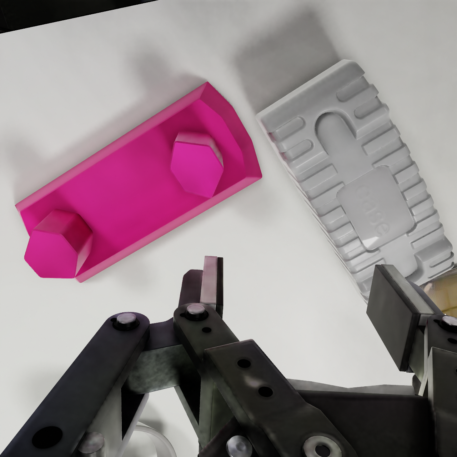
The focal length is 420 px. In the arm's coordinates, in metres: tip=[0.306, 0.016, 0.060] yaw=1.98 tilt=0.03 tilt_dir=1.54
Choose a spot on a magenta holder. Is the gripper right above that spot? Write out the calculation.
Magenta holder: at (191, 153)
Going straight down, the gripper lands at: (264, 198)
Offset right in the picture ≈ -0.046 m
Offset up in the picture ≈ 0.036 m
Picture right, in the arm's axes = (cos(yaw), sin(yaw)) = (cos(1.98), sin(1.98)) = (-0.398, 0.917)
Picture up, in the arm's axes = (-sin(yaw), cos(yaw)) = (-0.917, -0.398)
Move = offset right × picture right + offset up × picture up = -0.046 × (-0.398, 0.917) + 0.036 × (-0.917, -0.398) = (-0.015, -0.057) m
Target = tip + move = (0.306, 0.016) + (-0.015, -0.057) = (0.291, -0.041) m
Length of the move = √((-0.015)² + (-0.057)²) = 0.059 m
Lined up (within 0.02 m)? 0.059 ≥ 0.02, so no
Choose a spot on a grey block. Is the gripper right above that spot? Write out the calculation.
Grey block: at (360, 152)
Going straight down, the gripper lands at: (264, 198)
Offset right in the picture ≈ 0.039 m
Offset up in the picture ≈ 0.042 m
Picture right, in the arm's axes = (cos(yaw), sin(yaw)) = (cos(1.98), sin(1.98)) = (-0.398, 0.917)
Picture up, in the arm's axes = (-sin(yaw), cos(yaw)) = (-0.917, -0.398)
Move = offset right × picture right + offset up × picture up = 0.039 × (-0.398, 0.917) + 0.042 × (-0.917, -0.398) = (-0.054, 0.019) m
Target = tip + move = (0.306, 0.016) + (-0.054, 0.019) = (0.252, 0.035) m
Length of the move = √((-0.054)² + 0.019²) = 0.057 m
Lined up (within 0.02 m)? 0.057 ≥ 0.02, so no
